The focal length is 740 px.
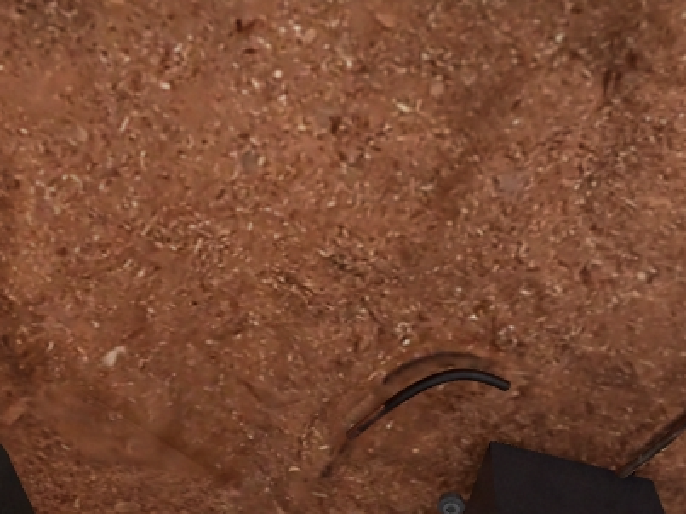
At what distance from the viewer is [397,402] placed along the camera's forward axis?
546mm

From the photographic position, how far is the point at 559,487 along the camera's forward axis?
53.9cm

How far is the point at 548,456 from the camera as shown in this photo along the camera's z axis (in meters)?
0.570

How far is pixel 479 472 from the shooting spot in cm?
58.5

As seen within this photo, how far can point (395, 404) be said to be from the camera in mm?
547

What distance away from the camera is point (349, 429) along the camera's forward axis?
1.904 feet

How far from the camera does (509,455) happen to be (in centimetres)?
56.2

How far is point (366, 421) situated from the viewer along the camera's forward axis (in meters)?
0.565
